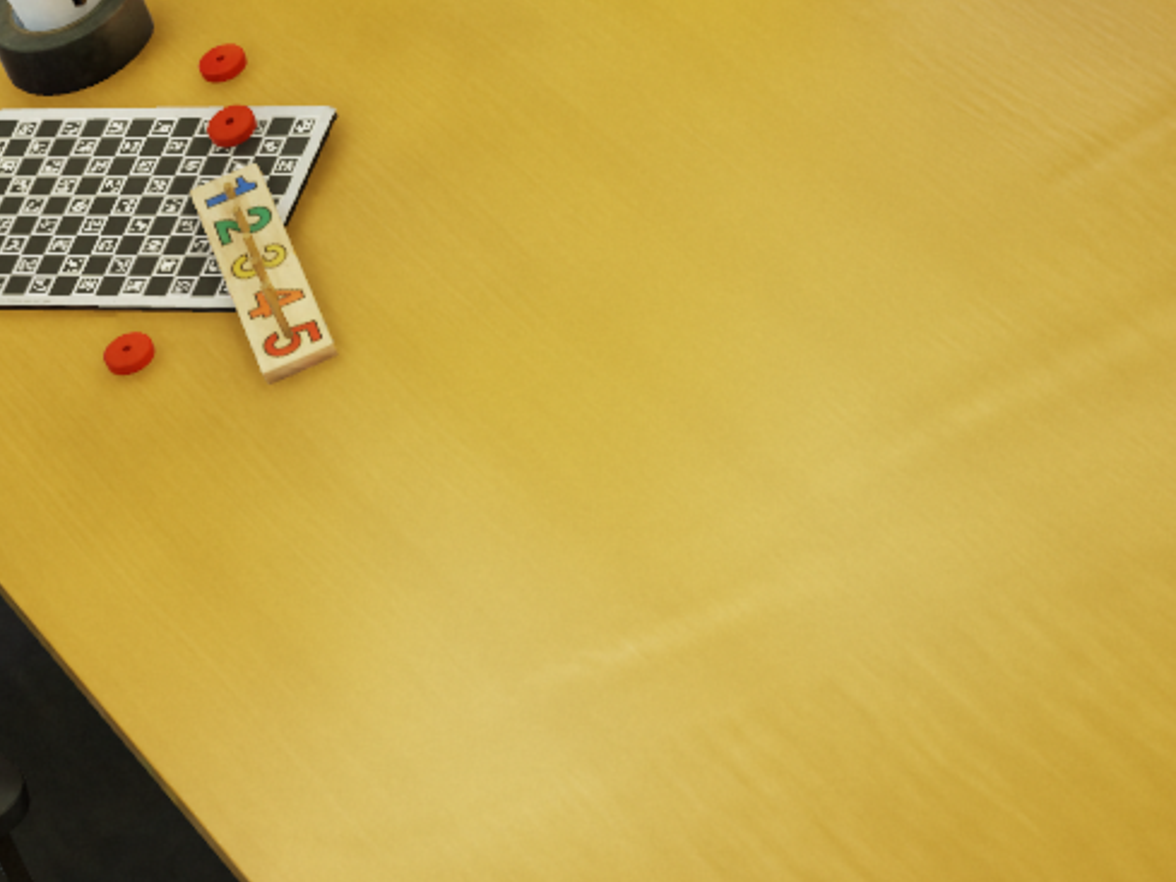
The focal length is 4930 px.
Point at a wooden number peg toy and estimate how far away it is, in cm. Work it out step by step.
Pixel: (248, 246)
Edge pixels: (228, 288), (298, 258)
Size in the image = √((298 - 228)² + (288 - 258)²) = 76 px
Real size ≈ 5.4 cm
Distance from the camera = focal length × real size / size in the image = 4930 × 5.4 / 76 = 350.3 cm
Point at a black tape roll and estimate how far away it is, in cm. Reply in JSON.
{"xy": [44, 68], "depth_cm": 378.9}
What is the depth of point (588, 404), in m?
3.319
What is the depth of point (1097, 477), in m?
3.102
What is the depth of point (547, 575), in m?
3.204
